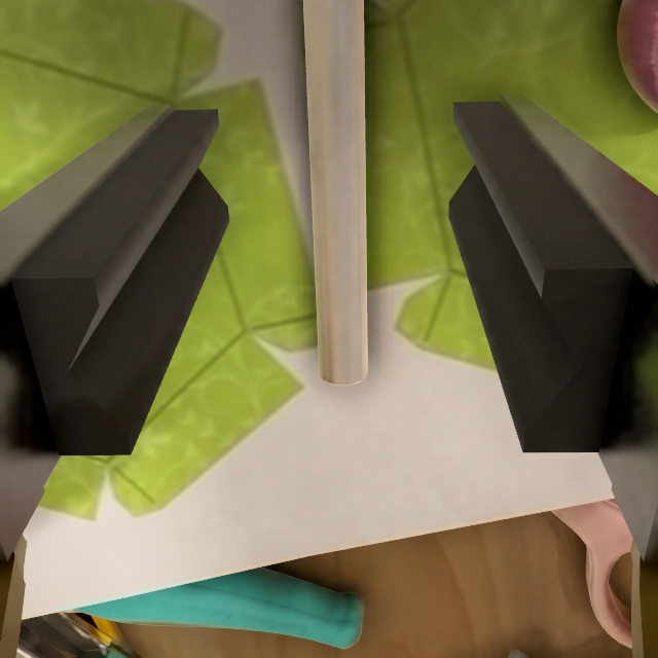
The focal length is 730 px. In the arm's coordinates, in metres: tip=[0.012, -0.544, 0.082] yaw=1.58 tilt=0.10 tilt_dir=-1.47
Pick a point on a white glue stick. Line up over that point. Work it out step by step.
White glue stick: pixel (336, 183)
Going straight down, the gripper lands at: (344, 145)
Offset right in the image ≈ -0.002 m
Offset up in the image ≈ -0.007 m
Image right, in the arm's axes = (cos(yaw), sin(yaw)) = (cos(1.58), sin(1.58)) = (-0.009, 1.000)
Image up, in the arm's axes = (-sin(yaw), cos(yaw)) = (-1.000, -0.009)
Move = offset right · image right + offset up · image up = -0.002 · (-0.009, 1.000) + (-0.007) · (-1.000, -0.009) = (0.007, -0.002) m
Target = tip + move = (0.012, -0.544) + (0.007, -0.002) = (0.019, -0.546) m
Distance to move = √(0.007² + (-0.002)²) = 0.007 m
Lined up before moving (within 0.02 m)? 0.007 < 0.02, so yes
